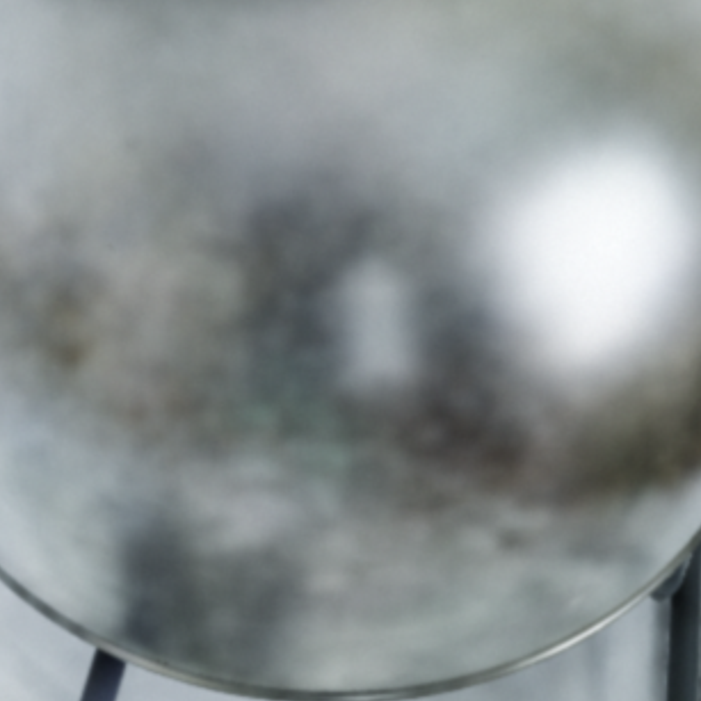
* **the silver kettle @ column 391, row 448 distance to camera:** 0.171 meters
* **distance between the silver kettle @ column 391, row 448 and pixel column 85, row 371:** 0.042 meters
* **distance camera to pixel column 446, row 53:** 0.157 meters
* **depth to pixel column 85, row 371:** 0.170 meters
